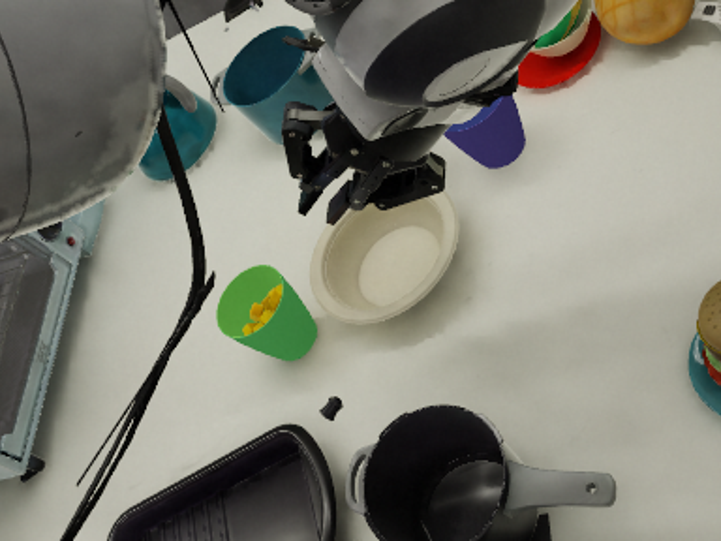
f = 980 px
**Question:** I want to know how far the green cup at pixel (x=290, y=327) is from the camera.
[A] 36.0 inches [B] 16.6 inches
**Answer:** A

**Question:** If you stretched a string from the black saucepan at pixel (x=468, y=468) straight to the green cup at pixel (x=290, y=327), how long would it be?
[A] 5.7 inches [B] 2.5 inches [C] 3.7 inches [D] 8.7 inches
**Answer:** D

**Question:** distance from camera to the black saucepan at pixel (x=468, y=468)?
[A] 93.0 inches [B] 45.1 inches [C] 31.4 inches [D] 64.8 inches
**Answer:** C

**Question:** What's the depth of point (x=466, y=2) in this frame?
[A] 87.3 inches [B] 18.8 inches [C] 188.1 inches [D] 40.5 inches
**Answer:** B

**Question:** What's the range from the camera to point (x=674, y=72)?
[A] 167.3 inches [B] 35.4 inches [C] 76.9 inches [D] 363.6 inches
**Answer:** B

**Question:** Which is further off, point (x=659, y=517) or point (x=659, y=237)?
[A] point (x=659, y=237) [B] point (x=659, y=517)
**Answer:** A

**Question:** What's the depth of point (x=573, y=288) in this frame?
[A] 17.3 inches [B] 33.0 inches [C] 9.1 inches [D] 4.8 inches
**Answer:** B

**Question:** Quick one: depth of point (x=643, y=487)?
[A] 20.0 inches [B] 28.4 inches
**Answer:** B

